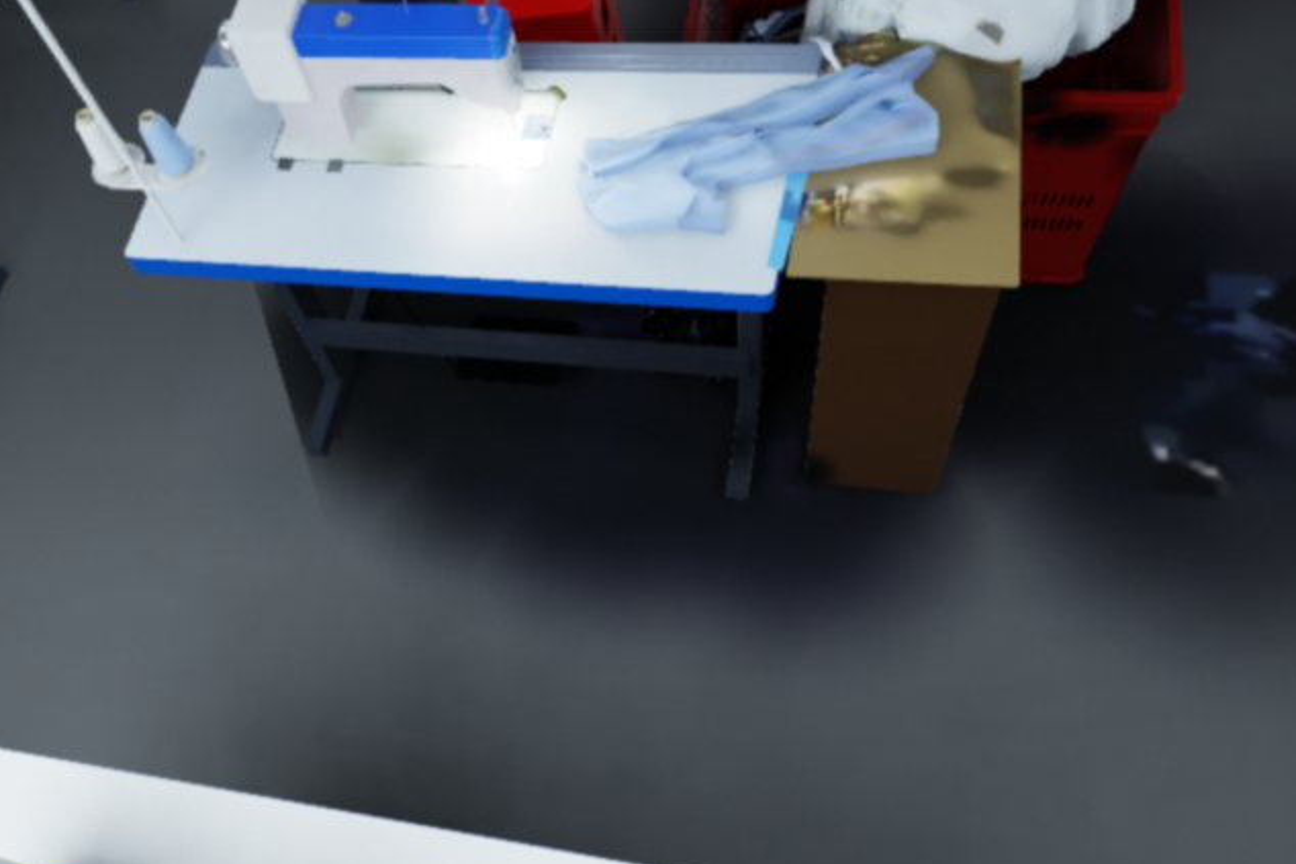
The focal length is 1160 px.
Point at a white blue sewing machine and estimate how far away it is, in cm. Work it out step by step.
Pixel: (493, 113)
Edge pixels: (247, 79), (522, 79)
Apparent span = 522 - 247 = 275 px
Actual span ≈ 45.8 cm
Depth = focal length * actual span / apparent span = 1160 * 45.8 / 275 = 193.2 cm
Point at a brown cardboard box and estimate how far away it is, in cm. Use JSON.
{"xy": [865, 227], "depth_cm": 175.4}
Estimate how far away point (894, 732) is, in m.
2.16
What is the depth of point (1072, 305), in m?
2.48
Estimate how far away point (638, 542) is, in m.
2.42
